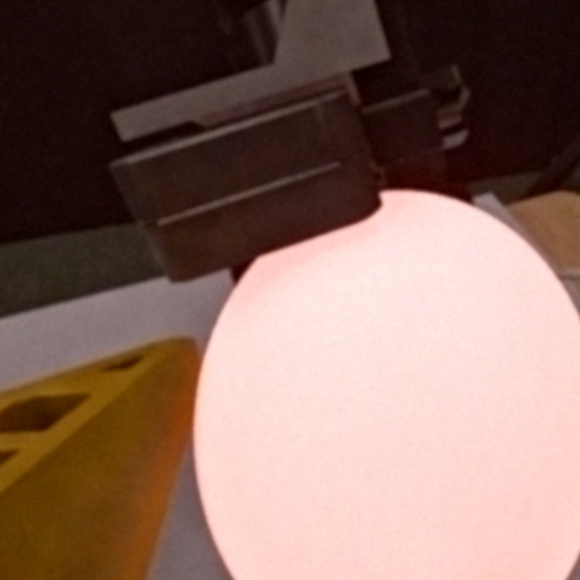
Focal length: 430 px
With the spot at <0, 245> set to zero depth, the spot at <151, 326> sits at -1.380 m.
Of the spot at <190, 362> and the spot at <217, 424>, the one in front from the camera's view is the spot at <217, 424>.
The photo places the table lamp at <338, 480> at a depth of 0.064 m.
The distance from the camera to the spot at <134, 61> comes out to 1.255 m.
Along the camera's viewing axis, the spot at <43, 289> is 1.533 m out.
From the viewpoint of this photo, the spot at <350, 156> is 0.071 m away.
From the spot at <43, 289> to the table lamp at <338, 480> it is 1.613 m.
